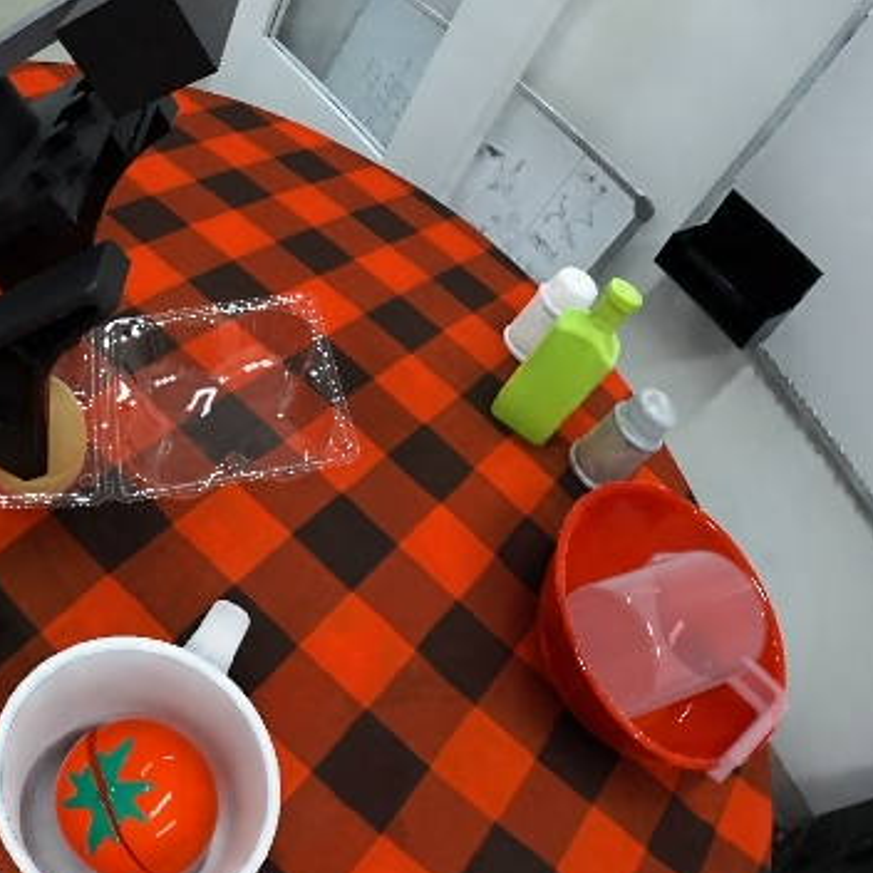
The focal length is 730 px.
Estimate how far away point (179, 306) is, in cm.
40.4
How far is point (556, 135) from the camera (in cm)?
122.2
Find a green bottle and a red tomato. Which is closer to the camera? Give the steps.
Green bottle: pixel (556, 398), depth ≈ 42.4 cm
Red tomato: pixel (80, 814), depth ≈ 21.5 cm
Compare the depths: 21.5 < 42.4
Closer to the camera: red tomato
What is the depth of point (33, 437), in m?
0.23
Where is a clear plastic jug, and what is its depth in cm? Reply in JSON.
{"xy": [688, 643], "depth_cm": 31.7}
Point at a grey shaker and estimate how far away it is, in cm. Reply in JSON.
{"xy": [638, 435], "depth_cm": 41.8}
